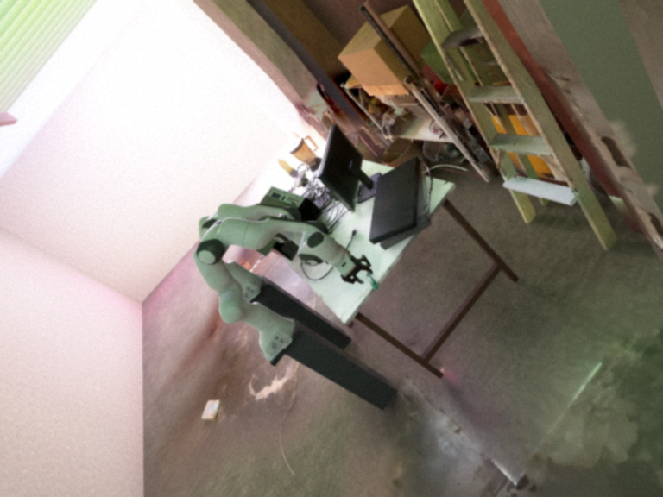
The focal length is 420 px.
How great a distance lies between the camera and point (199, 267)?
1755mm

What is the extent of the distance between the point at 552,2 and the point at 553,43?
0.396ft

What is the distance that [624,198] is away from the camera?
5.185 ft

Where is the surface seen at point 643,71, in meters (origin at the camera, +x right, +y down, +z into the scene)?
(0.869, -0.494, 1.176)

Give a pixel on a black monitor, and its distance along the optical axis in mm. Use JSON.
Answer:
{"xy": [339, 165], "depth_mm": 2153}

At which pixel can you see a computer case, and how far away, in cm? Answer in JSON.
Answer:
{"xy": [311, 209], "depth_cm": 246.1}

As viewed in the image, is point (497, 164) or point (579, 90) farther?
point (497, 164)

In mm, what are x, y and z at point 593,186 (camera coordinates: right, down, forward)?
(1277, -301, 2059)

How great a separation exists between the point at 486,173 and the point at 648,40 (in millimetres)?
1822

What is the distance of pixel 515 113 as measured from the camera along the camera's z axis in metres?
2.143

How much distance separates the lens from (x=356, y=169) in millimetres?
2245

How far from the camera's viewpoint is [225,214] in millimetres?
2077

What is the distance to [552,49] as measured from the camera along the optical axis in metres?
1.203

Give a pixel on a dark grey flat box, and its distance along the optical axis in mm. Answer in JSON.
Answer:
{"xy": [389, 242], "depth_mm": 1860}

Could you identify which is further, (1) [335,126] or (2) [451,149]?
(2) [451,149]

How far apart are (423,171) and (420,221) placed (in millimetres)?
357

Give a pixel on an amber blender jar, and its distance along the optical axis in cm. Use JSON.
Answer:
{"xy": [305, 150], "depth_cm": 295.6}

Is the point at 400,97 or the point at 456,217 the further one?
the point at 400,97

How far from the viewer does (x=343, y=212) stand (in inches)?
94.53

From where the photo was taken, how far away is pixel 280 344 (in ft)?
6.635

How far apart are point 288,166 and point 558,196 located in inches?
74.06
